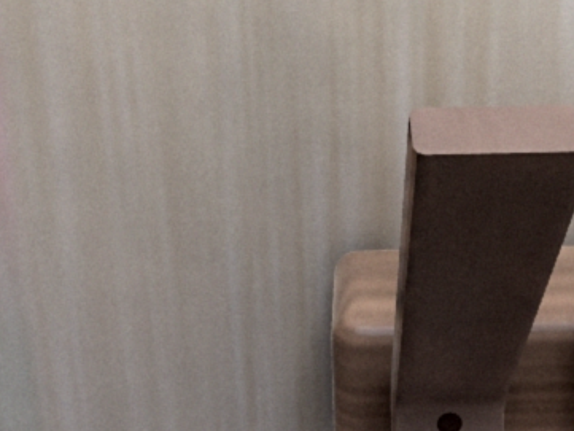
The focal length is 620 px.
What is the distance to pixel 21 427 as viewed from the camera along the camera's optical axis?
0.737 ft

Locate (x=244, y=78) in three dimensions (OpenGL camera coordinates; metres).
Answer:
(-0.012, 0.041, -0.184)

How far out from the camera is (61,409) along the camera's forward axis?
221 mm

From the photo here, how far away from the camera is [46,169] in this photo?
0.649 feet

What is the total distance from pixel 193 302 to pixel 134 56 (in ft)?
0.257

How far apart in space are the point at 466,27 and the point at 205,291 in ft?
0.375

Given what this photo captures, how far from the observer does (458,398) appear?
13.2 centimetres

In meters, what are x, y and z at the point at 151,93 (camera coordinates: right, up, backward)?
(-0.039, 0.037, -0.188)

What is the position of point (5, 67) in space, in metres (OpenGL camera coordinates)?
(-0.081, 0.044, -0.190)

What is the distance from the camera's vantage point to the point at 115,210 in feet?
0.655

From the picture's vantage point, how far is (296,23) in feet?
0.584

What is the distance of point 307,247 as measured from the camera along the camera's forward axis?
0.647ft

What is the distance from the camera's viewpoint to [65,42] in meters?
0.186

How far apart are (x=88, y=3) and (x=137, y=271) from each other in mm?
82

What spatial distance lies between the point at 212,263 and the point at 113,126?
0.168 feet

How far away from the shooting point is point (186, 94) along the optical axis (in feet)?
0.614
